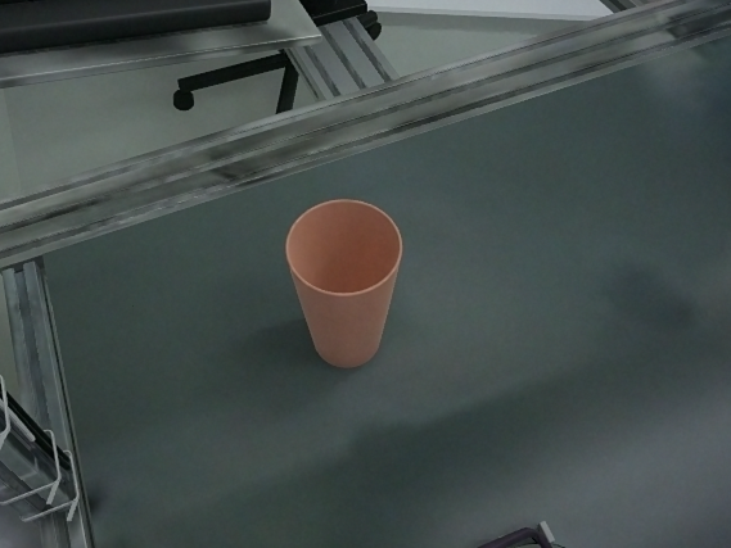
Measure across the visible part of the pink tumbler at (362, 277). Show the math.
True span ~ 7.4 cm
Opposite edges: (298, 297), (398, 266)
Span in the image = sqrt((398 - 298)**2 + (297 - 266)**2) = 105 px
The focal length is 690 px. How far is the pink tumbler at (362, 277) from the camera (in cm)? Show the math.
Distance = focal length * true span / span in the image = 690 * 7.4 / 105 = 48.6 cm
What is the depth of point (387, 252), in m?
0.49
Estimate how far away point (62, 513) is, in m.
0.49
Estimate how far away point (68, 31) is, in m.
0.29
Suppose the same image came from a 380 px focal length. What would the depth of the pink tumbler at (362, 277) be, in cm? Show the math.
Distance = focal length * true span / span in the image = 380 * 7.4 / 105 = 26.8 cm
